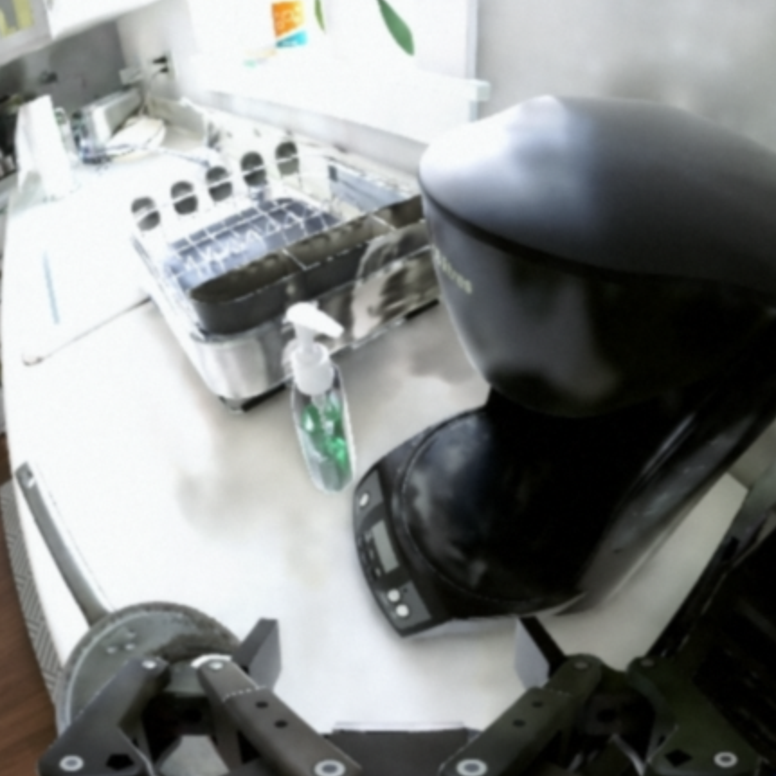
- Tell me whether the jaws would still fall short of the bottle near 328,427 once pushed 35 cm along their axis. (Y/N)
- N
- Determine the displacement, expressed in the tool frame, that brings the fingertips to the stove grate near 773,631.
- right 30.9 cm, down 9.6 cm, forward 10.9 cm
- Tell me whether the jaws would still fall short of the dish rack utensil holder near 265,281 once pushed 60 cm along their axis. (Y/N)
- N
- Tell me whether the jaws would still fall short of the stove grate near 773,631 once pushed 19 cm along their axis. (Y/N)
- N
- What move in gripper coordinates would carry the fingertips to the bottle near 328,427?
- left 4.9 cm, up 8.0 cm, forward 16.6 cm
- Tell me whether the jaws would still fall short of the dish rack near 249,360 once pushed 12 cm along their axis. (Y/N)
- Y
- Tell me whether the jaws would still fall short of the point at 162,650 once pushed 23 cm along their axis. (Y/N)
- N
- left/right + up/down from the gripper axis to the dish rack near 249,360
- left 12.6 cm, up 13.6 cm
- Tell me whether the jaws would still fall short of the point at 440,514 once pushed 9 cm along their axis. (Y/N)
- Y
